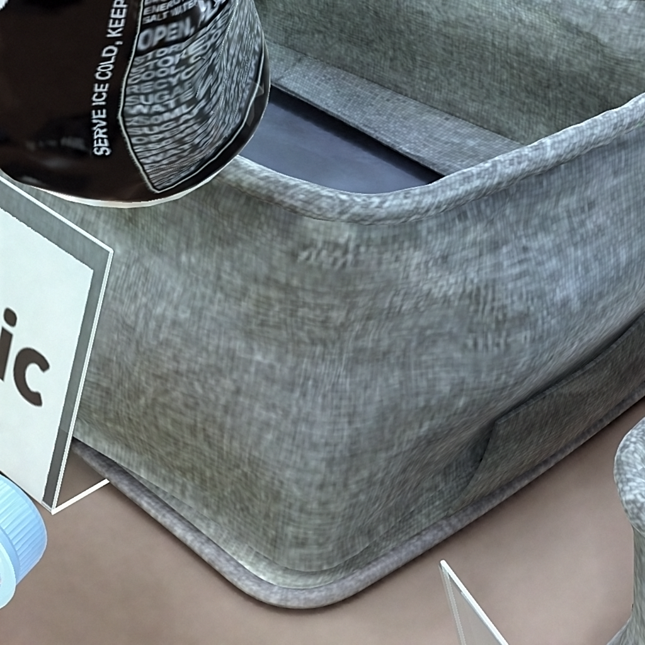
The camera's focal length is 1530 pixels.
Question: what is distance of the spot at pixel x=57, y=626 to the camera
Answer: 15.4 inches

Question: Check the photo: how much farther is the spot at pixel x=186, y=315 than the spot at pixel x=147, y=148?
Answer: 4.6 inches

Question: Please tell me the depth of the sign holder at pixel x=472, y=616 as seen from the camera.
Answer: 11.9 inches

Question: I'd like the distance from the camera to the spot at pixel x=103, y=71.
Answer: 10.0 inches

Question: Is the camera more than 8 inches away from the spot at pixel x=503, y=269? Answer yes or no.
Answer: yes

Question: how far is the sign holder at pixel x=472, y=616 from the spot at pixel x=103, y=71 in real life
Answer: 5.1 inches

